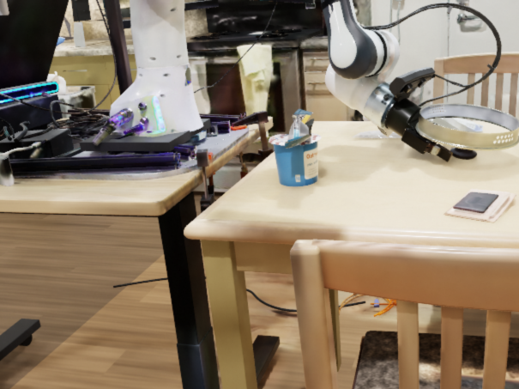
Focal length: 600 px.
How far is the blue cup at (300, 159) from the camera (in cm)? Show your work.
Real size ≈ 7.7 cm
Opposite edges: (276, 160), (318, 159)
Size in the image = √((318 − 276)² + (160 − 159)²) = 42 px
Depth = focal length × real size / size in the image = 600 × 7.7 / 42 = 110.0 cm
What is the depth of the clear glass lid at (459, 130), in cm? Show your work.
Real size ≈ 20.0 cm
Opposite edges: (415, 127), (518, 136)
Size in the image = √((518 − 415)² + (136 − 127)²) = 103 px
Depth = focal length × real size / size in the image = 600 × 20.0 / 103 = 116.5 cm
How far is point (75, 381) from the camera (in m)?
1.861
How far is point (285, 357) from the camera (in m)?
1.924
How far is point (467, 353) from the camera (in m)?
1.117
